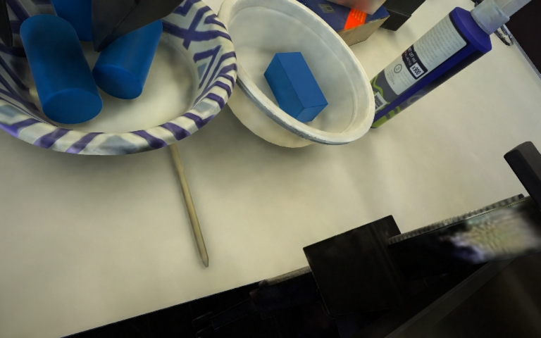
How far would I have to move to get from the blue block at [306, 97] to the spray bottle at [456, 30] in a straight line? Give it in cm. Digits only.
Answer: 14.4
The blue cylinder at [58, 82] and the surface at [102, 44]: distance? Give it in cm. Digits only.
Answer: 3.6
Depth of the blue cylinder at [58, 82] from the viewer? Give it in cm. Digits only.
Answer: 16.4
